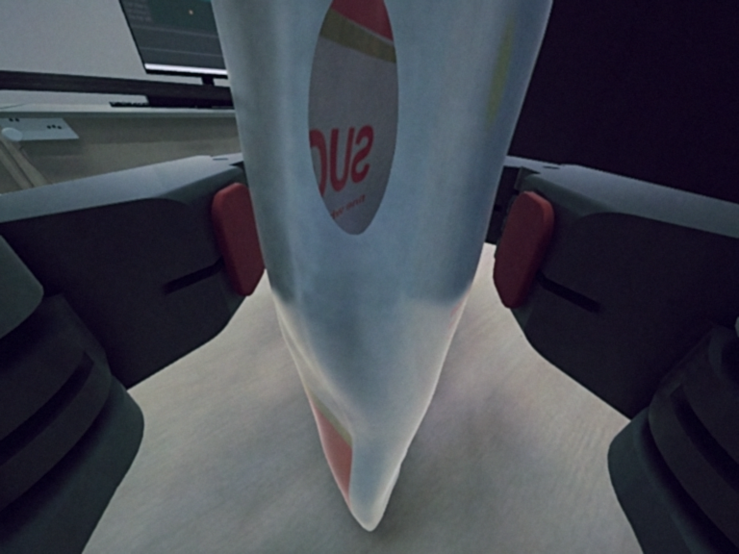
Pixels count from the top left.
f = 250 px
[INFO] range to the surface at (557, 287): 0.065 m.
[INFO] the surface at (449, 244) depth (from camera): 0.030 m.
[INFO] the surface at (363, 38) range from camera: 0.077 m.
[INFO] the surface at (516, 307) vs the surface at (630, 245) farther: The surface at (516, 307).
